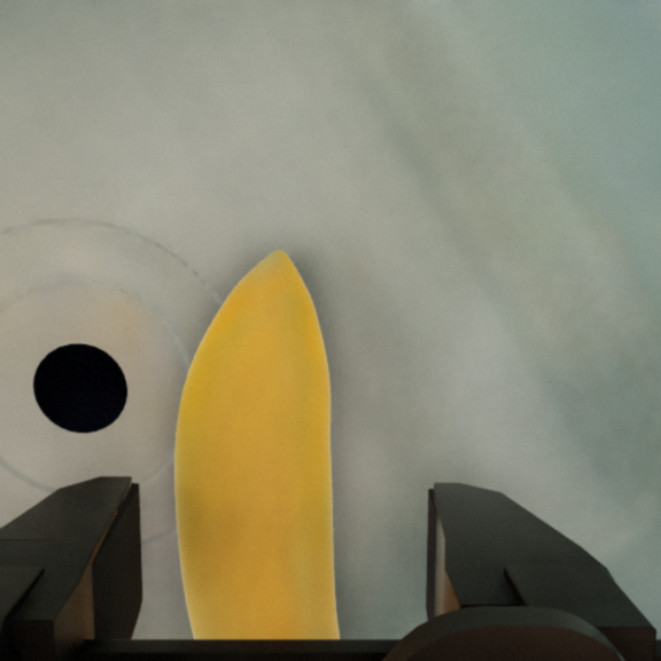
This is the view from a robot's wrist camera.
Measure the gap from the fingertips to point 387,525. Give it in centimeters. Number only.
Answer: 3.1
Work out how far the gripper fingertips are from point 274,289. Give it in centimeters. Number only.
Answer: 4.2
